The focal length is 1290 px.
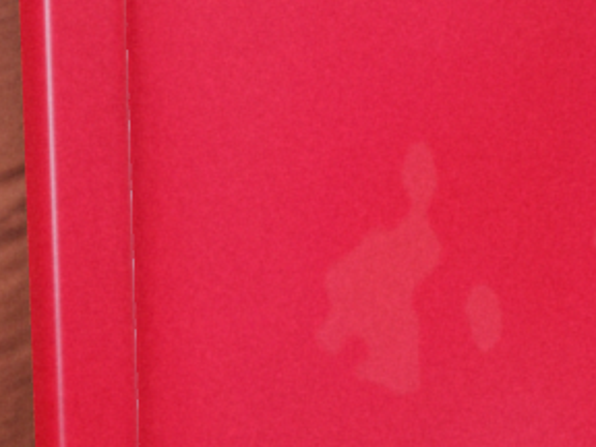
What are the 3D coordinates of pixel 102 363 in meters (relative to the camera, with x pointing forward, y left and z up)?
(0.098, 0.015, -0.011)

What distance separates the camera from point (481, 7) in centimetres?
15.0

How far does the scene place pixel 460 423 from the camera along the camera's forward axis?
0.489ft

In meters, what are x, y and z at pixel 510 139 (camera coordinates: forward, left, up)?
(0.154, -0.024, 0.010)

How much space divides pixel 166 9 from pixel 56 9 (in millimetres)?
28

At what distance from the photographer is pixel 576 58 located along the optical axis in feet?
0.528

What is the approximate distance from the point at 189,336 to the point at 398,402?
0.029 metres

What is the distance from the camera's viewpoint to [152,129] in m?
0.122

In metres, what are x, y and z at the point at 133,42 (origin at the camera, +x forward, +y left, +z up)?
(0.120, 0.015, 0.017)

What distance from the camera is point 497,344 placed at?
0.501 ft

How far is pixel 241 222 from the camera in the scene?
12.9 centimetres

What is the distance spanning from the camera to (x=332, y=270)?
13.6 cm

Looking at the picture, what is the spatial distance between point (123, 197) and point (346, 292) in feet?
0.143

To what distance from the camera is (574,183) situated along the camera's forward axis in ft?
0.528

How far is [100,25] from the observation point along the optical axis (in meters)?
0.098
